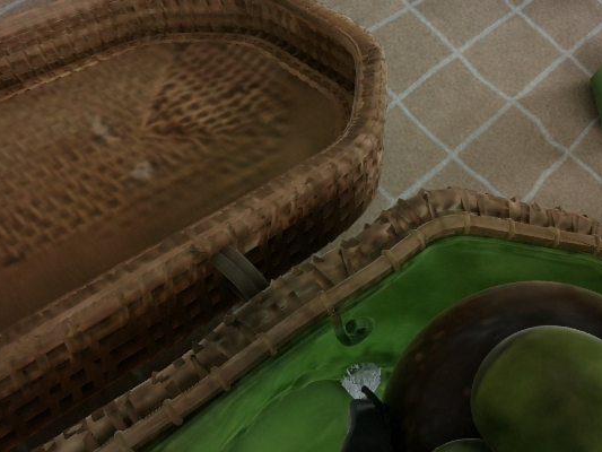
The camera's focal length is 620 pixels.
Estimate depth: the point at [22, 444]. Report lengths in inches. Approx. 9.3 in.
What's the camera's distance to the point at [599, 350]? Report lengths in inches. Approx. 3.1 in.
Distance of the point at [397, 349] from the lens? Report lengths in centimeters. Approx. 22.9 cm.
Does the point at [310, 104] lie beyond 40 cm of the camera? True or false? False.
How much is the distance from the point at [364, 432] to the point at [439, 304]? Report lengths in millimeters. Approx. 113 mm.
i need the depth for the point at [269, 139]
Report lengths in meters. Approx. 0.231 m.
